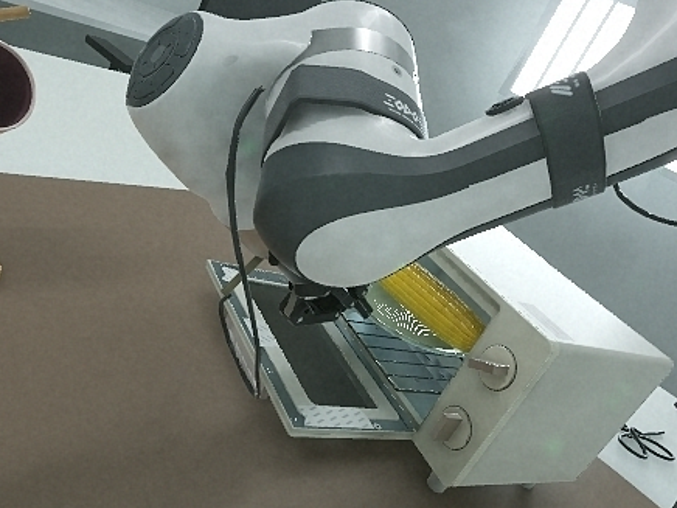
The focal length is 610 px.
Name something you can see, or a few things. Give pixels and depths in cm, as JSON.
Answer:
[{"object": "black power cord", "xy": [634, 432], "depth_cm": 93.3}]

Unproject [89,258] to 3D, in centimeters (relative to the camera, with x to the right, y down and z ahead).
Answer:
(-29.4, 0.5, 69.8)

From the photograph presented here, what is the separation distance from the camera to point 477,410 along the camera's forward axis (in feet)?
1.834

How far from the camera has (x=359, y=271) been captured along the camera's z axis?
1.082 feet

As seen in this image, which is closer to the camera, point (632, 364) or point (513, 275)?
point (632, 364)

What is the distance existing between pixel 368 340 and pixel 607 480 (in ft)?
1.176

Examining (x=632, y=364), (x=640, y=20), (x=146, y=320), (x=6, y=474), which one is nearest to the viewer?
(x=640, y=20)

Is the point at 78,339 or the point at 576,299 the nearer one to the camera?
the point at 78,339

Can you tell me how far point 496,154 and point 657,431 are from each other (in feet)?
2.994

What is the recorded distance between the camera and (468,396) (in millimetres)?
570

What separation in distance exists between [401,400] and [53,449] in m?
0.355

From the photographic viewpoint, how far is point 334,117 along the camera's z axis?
0.321 m

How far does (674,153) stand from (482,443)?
1.062 feet

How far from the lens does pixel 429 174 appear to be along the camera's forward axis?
29.8 centimetres

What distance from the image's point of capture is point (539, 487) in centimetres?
70.8

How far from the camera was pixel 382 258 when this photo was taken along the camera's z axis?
32.5cm

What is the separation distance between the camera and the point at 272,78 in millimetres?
365

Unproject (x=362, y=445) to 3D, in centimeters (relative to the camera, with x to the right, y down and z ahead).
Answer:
(2.5, 19.7, 62.4)
